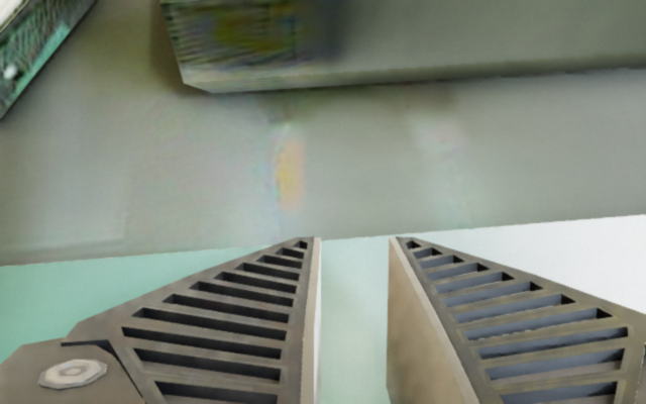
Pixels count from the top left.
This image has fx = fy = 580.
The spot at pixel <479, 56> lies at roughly 0.160 m from the camera.
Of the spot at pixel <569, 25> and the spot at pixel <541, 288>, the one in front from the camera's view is the spot at pixel <541, 288>.
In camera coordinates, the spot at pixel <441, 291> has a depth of 0.075 m.
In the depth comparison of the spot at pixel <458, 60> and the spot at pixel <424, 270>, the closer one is the spot at pixel <424, 270>.
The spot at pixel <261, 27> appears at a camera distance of 0.145 m.
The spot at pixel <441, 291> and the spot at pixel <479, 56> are 0.104 m apart.
